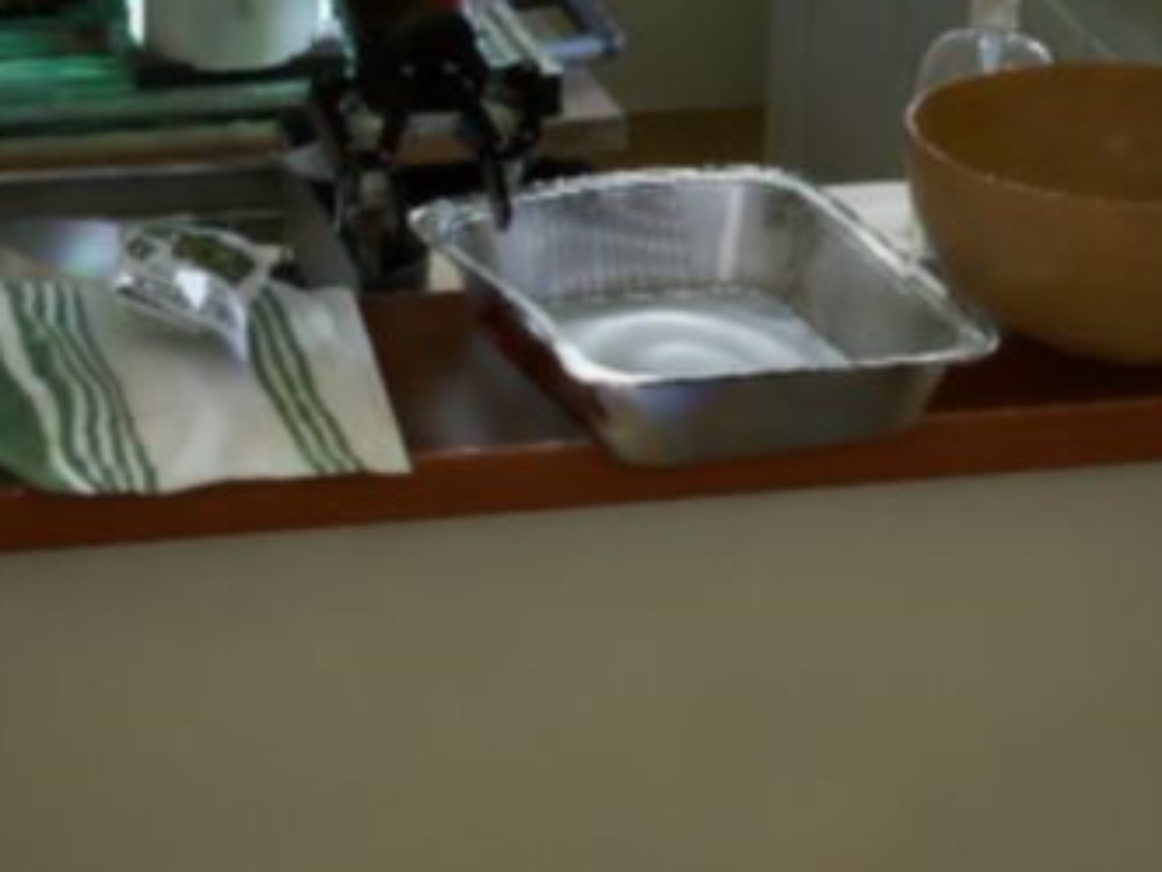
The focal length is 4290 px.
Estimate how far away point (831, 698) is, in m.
2.612
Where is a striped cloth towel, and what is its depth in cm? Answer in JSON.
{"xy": [47, 369], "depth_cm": 248.2}
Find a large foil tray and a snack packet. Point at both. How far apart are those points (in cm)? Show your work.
Large foil tray: at (631, 281), depth ≈ 265.0 cm
Snack packet: at (176, 260), depth ≈ 253.5 cm
Offset in the image plane ≈ 26.7 cm
Depth offset = 265.0 − 253.5 = 11.5 cm
Total distance = √(offset in the image plane² + depth offset²) = √(26.7² + 11.5²) = 29.1 cm
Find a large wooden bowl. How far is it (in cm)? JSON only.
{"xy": [1121, 264], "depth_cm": 246.3}
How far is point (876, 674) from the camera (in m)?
2.613
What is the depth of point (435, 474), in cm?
241.7
